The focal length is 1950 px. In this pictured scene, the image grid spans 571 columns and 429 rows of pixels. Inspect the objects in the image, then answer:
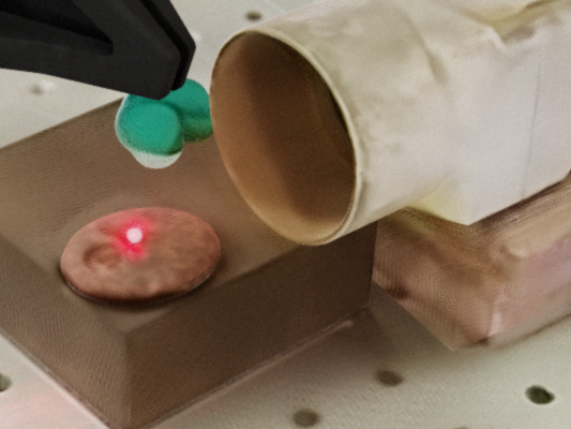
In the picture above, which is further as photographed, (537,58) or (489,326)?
(489,326)

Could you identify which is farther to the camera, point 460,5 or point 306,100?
point 306,100

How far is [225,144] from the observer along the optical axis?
1.445 feet

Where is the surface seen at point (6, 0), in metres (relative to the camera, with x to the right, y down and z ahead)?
(-0.070, -0.053, 0.487)

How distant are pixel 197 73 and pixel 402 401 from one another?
0.484 feet

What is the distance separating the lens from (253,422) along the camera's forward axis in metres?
0.441

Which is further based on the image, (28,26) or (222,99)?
(28,26)

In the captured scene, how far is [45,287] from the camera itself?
43.7 cm

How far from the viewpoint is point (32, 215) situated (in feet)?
1.474

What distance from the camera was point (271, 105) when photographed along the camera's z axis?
0.448 m

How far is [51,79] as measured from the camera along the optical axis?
0.552m

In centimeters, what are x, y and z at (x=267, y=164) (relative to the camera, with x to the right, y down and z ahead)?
(-0.4, -1.1, 44.5)

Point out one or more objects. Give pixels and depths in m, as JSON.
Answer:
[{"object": "white wrapped extraction nozzle", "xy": [500, 33], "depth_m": 0.427}]

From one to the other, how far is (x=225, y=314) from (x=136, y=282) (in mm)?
25

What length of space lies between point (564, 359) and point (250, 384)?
76 millimetres

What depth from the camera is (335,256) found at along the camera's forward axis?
0.456 metres

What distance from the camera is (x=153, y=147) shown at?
0.461 m

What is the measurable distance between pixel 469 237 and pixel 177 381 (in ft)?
0.265
